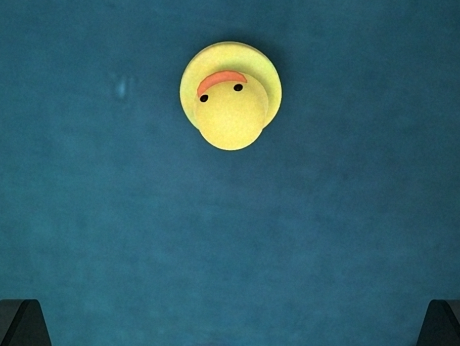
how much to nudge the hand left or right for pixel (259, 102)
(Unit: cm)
1.2 cm to the right.
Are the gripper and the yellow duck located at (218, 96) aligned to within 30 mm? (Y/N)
Y.
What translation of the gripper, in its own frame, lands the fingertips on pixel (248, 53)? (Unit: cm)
0.8 cm to the right, 2.1 cm up, 13.0 cm forward.
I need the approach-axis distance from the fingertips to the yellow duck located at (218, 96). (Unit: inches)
4.0 in.
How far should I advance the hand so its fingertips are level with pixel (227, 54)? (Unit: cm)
13.0 cm.
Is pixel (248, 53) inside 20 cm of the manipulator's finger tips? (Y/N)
Y.
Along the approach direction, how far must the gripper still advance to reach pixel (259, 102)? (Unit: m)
0.105 m.
